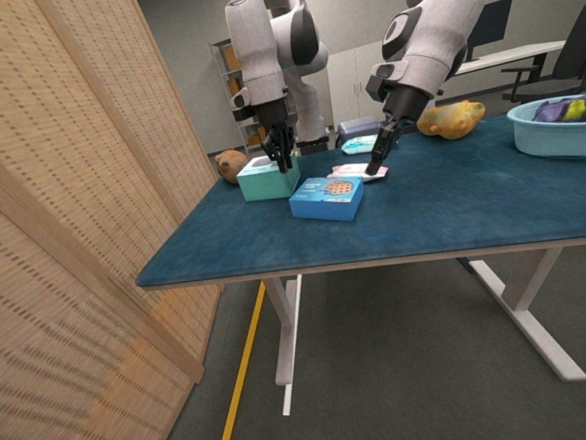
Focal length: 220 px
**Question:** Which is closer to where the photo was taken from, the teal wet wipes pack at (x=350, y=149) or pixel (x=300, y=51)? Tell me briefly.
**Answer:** Pixel (x=300, y=51) is nearer the lens.

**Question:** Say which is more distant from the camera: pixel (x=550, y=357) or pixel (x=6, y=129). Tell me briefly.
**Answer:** I think pixel (x=550, y=357).

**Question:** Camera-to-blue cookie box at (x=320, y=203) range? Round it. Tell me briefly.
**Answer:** Somewhere near 53 cm.

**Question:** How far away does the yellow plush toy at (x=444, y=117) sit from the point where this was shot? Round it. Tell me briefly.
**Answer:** Roughly 74 cm from the viewpoint.

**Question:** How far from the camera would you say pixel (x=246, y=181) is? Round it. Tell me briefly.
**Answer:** The depth is 70 cm.

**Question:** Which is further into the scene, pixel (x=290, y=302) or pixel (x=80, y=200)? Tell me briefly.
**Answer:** Pixel (x=290, y=302) is further.

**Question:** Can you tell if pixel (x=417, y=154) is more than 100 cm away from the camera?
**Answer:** nope

